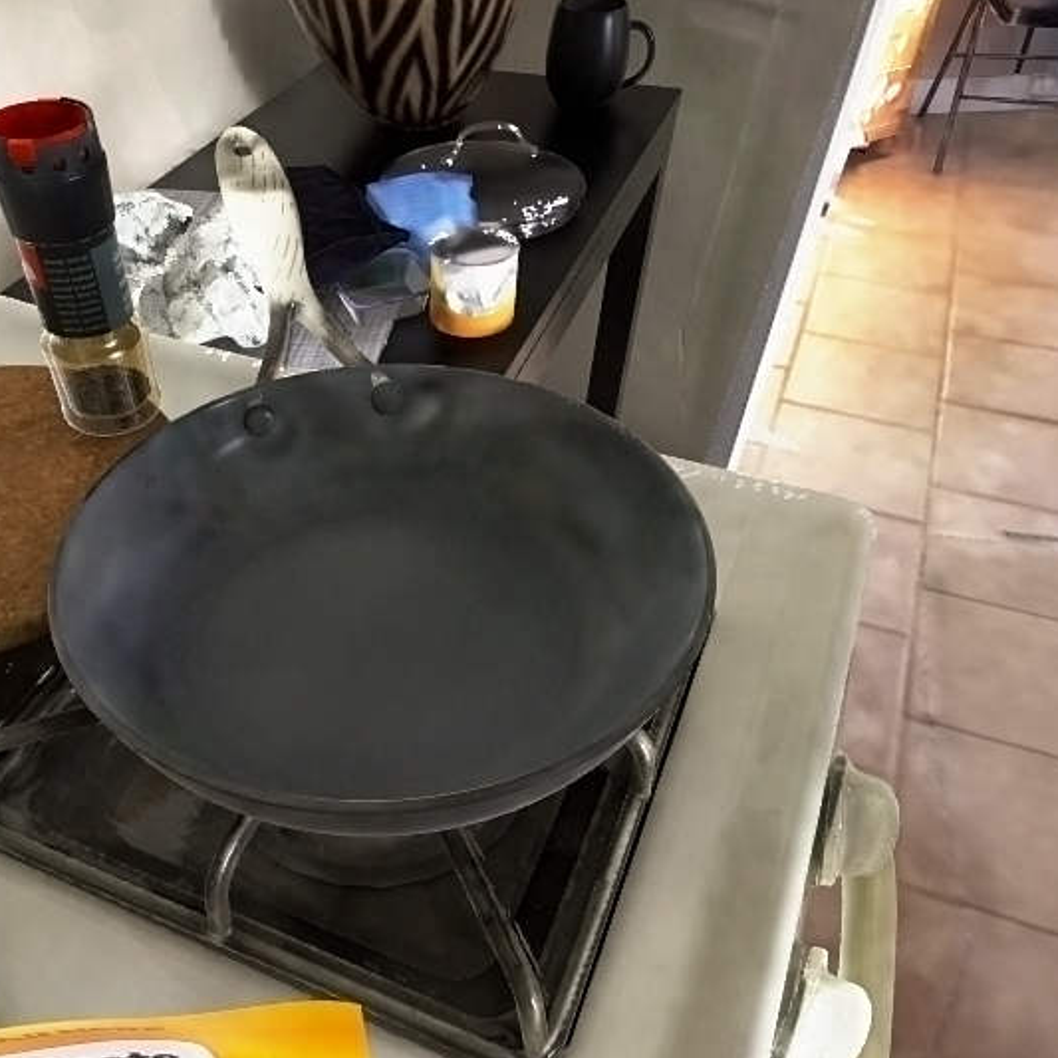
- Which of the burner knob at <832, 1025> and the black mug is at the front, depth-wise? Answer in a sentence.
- The burner knob at <832, 1025> and the black mug differ in depth, and the closer of them is the burner knob.
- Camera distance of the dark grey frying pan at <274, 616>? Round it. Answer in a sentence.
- Seen from the camera, the dark grey frying pan at <274, 616> lies at a depth of 34 cm.
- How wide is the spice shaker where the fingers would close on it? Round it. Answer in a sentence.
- To grasp the spice shaker, the gripper must open about 4 cm.
